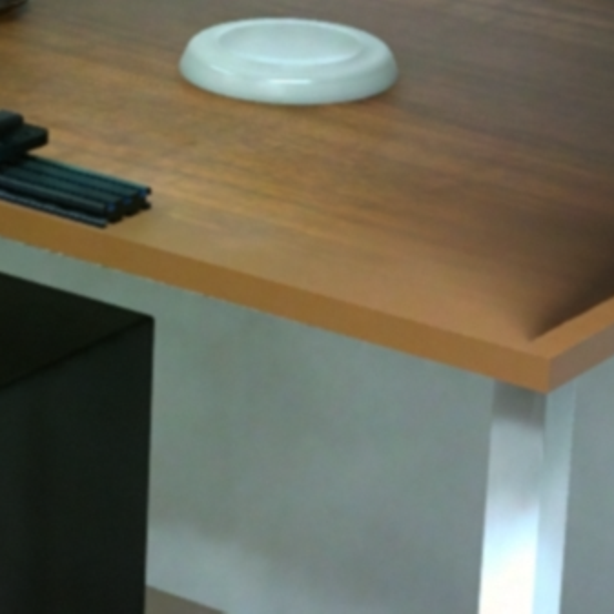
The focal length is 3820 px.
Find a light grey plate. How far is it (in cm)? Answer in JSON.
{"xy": [294, 70], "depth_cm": 315.4}
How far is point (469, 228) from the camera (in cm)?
286.3
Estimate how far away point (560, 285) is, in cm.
275.3
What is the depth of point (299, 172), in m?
2.980
